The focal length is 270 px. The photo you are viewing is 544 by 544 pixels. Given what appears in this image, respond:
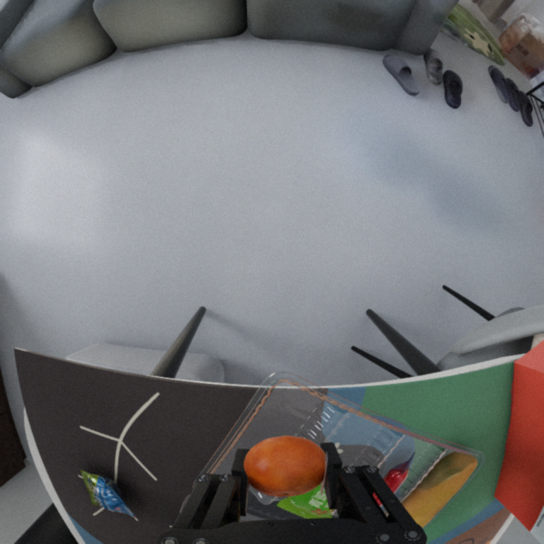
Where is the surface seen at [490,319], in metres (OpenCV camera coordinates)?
(0.620, 0.134, 0.578)

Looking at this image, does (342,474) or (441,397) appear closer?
(342,474)

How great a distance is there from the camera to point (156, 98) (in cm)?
87.2

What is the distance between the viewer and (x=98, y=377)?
15.7 cm

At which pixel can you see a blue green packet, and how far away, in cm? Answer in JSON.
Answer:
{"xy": [95, 483], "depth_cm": 13.6}

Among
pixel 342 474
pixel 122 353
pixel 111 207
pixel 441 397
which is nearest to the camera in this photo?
pixel 342 474

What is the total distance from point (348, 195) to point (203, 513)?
927 millimetres

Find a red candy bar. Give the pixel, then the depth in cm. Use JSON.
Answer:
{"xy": [399, 476], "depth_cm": 13.4}

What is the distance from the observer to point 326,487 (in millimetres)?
97

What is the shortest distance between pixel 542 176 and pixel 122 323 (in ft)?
7.23

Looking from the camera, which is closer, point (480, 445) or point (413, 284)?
point (480, 445)

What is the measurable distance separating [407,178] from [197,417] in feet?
3.34

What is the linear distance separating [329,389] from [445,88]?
140.2 centimetres

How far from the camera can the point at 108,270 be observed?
2.861ft

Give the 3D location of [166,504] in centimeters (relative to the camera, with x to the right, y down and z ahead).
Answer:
(-9.0, 19.9, 15.6)

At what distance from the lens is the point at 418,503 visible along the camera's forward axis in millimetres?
136

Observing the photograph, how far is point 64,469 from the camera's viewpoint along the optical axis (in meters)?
0.15

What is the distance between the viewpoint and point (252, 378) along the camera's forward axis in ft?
2.88

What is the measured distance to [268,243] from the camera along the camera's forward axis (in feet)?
2.88

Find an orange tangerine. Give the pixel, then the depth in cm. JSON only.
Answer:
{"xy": [280, 456], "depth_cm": 9.8}
